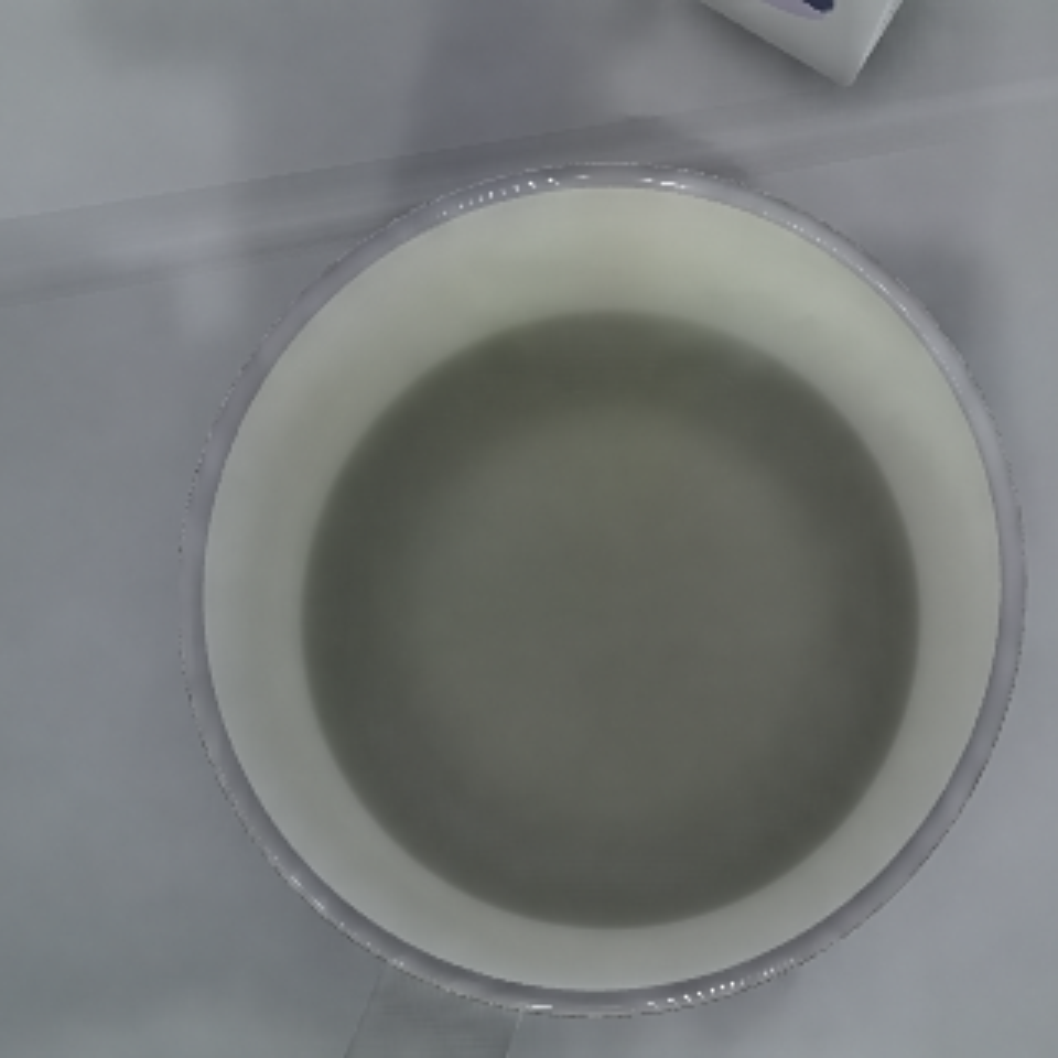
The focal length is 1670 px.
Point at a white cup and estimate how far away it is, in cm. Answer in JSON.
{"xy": [738, 692], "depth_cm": 24.4}
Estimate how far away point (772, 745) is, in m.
0.243
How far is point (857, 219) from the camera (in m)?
0.257
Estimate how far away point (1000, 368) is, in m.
0.255
